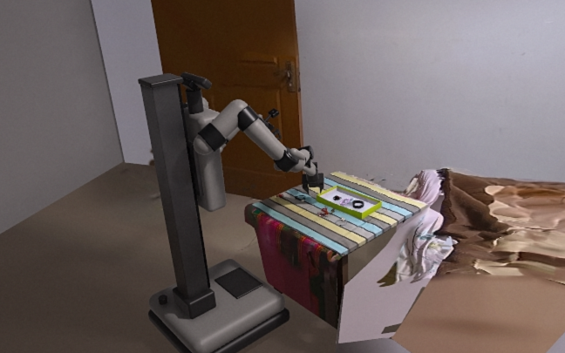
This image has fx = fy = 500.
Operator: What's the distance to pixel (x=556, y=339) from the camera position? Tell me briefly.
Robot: Roughly 1.47 m.
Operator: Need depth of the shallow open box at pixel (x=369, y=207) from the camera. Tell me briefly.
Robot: Estimated at 2.35 m.
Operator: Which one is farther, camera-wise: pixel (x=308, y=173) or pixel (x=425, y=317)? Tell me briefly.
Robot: Pixel (x=308, y=173), by depth.
